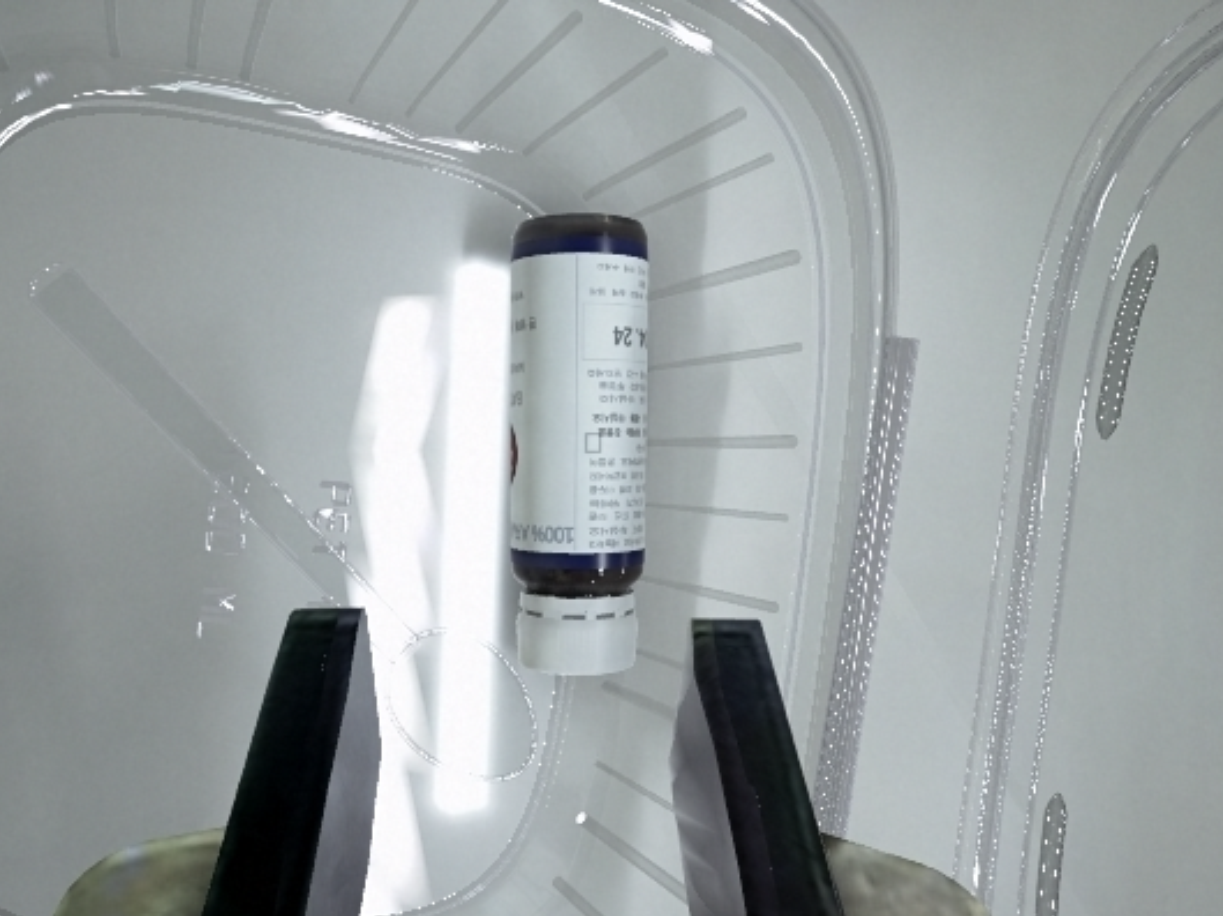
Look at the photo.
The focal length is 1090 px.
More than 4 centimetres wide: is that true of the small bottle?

no

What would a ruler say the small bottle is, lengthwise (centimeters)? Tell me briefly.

6.4 centimetres.

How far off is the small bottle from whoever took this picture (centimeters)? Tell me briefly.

I'd say 18.2 centimetres.

